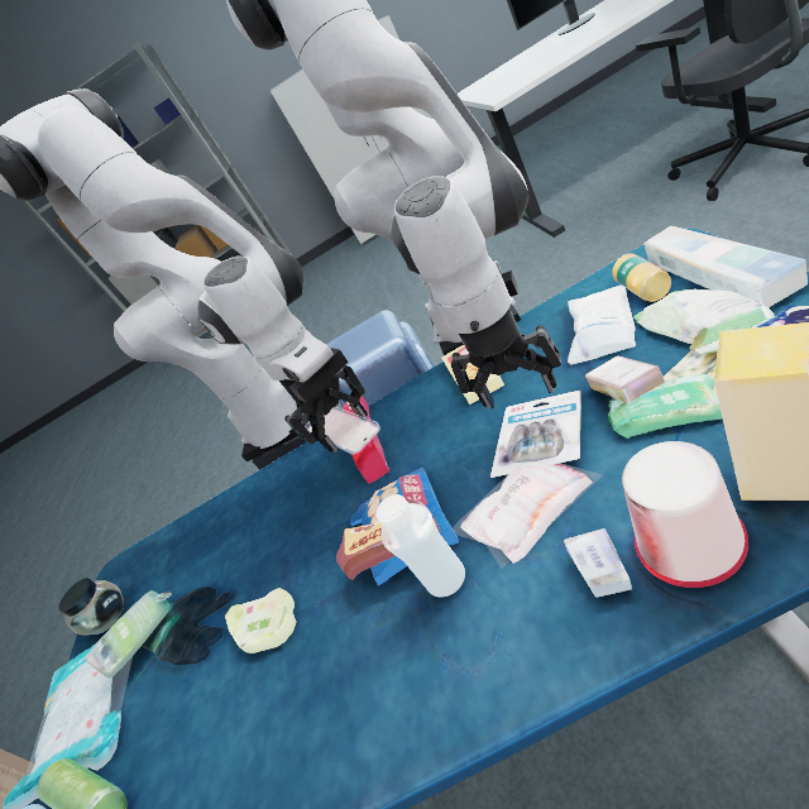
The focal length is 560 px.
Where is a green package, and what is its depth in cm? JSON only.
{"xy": [695, 405], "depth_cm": 73.2}
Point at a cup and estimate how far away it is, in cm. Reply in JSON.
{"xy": [697, 507], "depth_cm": 53.2}
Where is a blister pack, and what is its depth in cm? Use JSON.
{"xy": [532, 437], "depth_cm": 82.4}
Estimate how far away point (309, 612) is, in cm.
83.4
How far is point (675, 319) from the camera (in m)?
0.864
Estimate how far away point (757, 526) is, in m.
0.610
